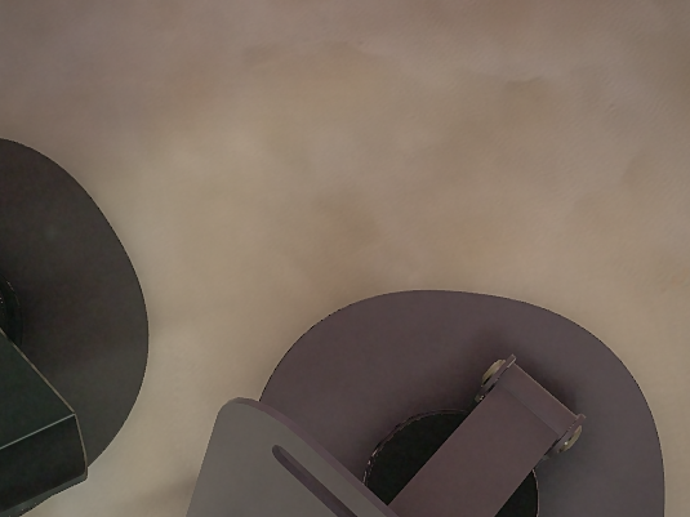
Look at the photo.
Can you tell me which is farther away, the surface at <524, 417> or the surface at <197, 502>? Reply in plain English. The more distant is the surface at <524, 417>.
How far does the camera sit from the surface at <471, 424>? Roughly is fine. Reply in plain English. About 19 cm.
I want to know how far the surface at <111, 173> is from the camera. Roughly is fine. Reply in plain English. That's 23 cm.
Tell me the distance from the viewpoint to the surface at <374, 459>. Roughly is fine. Reply in plain English. That's 21 cm.
Depth of the surface at <569, 347> from the viewer? Roughly is fine. Reply in plain English. It's 21 cm away.
i need the depth for the surface at <637, 7>
Roughly is fine. Reply in plain English. Roughly 23 cm from the viewpoint.
